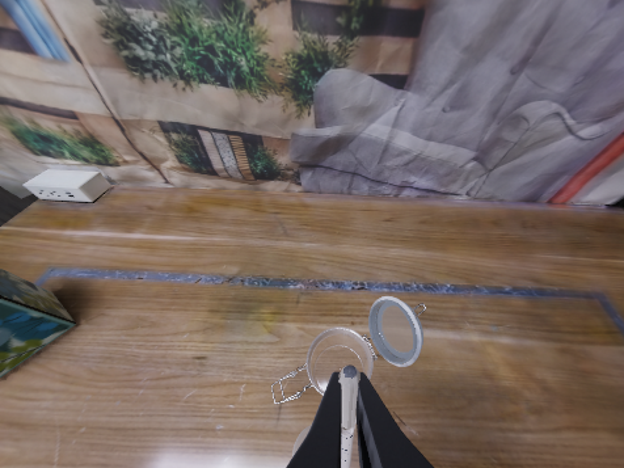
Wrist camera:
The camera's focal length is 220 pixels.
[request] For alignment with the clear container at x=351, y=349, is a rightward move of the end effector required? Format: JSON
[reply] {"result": true}
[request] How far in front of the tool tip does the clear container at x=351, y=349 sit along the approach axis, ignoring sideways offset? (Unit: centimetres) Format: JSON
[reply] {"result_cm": 21.9}
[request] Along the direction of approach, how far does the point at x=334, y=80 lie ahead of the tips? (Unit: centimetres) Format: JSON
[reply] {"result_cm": 36.5}
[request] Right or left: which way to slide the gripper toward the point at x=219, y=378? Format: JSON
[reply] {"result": "left"}
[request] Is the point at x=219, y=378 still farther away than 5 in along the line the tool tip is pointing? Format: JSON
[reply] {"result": true}
